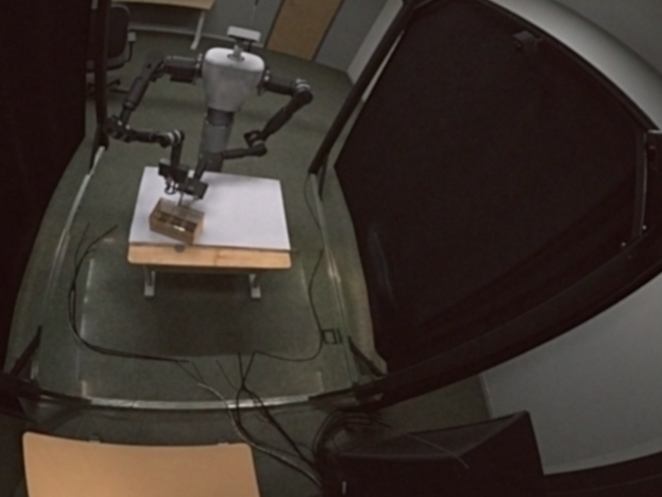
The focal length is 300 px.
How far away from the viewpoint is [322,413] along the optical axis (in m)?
1.695

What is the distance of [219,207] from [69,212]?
1.314 m

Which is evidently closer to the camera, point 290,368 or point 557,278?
point 557,278

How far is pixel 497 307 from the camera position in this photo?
3.802 feet

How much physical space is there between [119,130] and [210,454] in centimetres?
132.4

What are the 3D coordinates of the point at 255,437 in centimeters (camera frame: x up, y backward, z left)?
(-107.8, -143.9, 42.5)

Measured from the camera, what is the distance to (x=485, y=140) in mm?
1274

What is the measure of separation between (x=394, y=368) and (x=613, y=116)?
5.952ft

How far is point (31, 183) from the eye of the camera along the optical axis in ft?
3.702

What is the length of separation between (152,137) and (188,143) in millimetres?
1601

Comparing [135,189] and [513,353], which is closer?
[513,353]

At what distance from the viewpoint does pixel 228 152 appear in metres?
1.471

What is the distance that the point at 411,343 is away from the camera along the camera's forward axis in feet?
5.451

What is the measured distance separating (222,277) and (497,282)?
64.19 inches

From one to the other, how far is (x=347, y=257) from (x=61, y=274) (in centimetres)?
217.4

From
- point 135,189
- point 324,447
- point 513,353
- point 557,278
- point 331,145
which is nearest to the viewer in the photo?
point 513,353

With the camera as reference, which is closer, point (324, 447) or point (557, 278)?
point (557, 278)

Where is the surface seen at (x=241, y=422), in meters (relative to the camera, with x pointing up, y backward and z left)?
(-0.990, -1.465, 0.504)

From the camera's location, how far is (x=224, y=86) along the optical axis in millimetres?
1264

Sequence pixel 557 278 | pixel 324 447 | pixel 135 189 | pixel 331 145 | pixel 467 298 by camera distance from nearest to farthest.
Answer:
pixel 557 278 < pixel 467 298 < pixel 324 447 < pixel 135 189 < pixel 331 145

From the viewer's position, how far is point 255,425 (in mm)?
1487

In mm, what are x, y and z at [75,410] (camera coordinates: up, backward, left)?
(-881, -1039, 1381)

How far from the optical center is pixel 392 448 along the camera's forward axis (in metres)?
1.374
